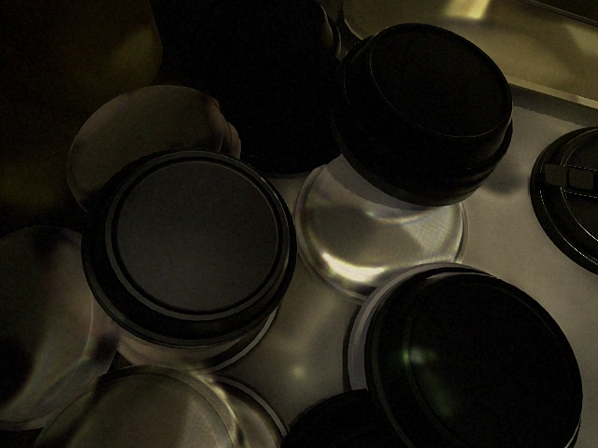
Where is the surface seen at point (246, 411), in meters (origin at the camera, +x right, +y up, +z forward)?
(-0.022, -0.079, 0.185)

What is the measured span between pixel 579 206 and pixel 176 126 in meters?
0.210

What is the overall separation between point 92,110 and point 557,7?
0.928 ft

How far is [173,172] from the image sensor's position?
0.185 metres

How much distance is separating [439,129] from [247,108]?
0.333ft

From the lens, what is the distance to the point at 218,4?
10.28 inches

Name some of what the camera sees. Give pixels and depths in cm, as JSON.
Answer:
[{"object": "black lid", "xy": [190, 233], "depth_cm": 17.9}]

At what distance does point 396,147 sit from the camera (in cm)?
19.0

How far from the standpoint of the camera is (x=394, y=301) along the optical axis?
0.189 meters

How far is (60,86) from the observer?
0.770 ft

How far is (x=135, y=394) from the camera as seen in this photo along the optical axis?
16.8 centimetres

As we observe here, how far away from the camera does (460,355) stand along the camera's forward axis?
169 millimetres

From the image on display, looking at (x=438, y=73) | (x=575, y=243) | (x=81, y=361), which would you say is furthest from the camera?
(x=575, y=243)

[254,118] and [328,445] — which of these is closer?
[328,445]

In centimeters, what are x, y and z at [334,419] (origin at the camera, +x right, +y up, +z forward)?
(1.5, -7.9, 17.8)

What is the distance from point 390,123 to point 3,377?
19.5cm

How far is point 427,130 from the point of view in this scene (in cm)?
18.3
